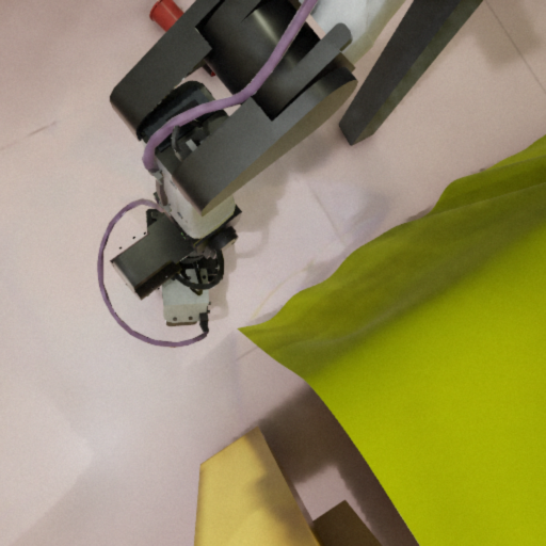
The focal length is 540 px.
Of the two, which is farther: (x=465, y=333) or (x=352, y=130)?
(x=352, y=130)

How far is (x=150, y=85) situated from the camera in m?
0.318

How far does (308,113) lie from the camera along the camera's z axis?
0.998 feet

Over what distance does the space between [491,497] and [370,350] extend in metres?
0.107

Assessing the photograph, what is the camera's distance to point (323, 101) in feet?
1.001

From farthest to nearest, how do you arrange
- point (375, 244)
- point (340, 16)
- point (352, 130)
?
point (352, 130)
point (375, 244)
point (340, 16)

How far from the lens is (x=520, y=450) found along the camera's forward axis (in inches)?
12.17

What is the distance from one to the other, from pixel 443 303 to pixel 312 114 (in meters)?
0.145

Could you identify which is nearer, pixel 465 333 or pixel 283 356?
pixel 465 333

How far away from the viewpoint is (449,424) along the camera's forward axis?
313 mm

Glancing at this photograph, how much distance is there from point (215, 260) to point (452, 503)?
1.606 ft

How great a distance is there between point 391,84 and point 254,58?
1.324 feet

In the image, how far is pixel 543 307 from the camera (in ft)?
1.059

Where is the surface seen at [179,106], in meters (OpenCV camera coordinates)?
(-0.060, -0.108, 0.348)

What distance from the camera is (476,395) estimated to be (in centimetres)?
31.5

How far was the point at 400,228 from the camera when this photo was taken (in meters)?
0.781

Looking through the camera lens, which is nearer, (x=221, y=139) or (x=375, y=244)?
(x=221, y=139)

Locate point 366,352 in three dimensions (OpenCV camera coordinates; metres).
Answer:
(0.060, 0.051, 0.344)

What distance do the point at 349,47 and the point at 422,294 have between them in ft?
0.591

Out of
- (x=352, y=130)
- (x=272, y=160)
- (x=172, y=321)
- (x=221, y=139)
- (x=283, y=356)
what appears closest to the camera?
(x=221, y=139)

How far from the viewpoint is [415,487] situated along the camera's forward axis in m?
0.301

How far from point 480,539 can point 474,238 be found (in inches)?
10.36

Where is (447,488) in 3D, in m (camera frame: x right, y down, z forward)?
(0.099, 0.123, 0.306)
